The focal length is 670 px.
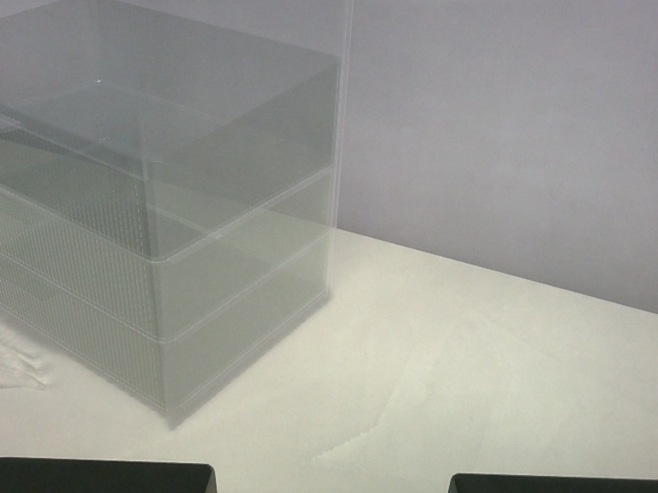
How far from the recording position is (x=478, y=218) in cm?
55.7

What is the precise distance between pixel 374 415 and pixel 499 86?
26.1 centimetres

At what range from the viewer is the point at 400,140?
55.3 centimetres

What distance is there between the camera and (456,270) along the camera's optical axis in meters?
0.543

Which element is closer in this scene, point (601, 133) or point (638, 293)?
point (601, 133)

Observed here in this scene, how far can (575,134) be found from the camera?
1.617ft

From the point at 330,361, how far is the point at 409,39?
0.824ft

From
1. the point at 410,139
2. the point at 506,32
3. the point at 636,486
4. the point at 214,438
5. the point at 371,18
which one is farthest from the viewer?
the point at 410,139

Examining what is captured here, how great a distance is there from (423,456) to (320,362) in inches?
3.76

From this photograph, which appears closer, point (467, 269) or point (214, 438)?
point (214, 438)

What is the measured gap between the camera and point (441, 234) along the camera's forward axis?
57.8cm

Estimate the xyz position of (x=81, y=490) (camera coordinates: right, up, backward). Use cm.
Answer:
(-1.8, -1.8, -4.9)

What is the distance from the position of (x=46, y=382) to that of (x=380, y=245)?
0.282 metres

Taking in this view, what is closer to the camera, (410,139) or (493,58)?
(493,58)

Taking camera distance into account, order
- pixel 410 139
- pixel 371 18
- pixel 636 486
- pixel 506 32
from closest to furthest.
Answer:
pixel 636 486, pixel 506 32, pixel 371 18, pixel 410 139

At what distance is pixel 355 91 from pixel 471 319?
0.207 metres

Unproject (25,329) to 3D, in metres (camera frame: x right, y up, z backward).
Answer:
(-0.204, -0.056, -0.450)

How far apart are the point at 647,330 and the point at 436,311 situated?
154 mm

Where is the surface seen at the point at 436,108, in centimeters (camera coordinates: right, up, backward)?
(8.5, 10.9, -52.7)

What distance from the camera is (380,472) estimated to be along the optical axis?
0.366 metres

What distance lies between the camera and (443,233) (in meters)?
0.577

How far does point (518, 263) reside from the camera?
0.561 m

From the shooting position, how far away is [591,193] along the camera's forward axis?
0.508 meters
